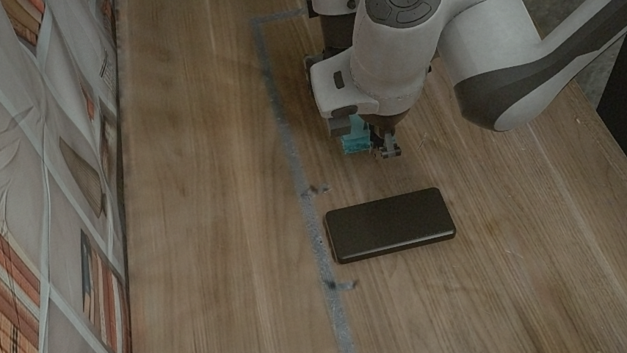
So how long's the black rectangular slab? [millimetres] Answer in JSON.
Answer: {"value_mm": 169}
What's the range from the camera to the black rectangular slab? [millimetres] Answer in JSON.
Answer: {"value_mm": 863}
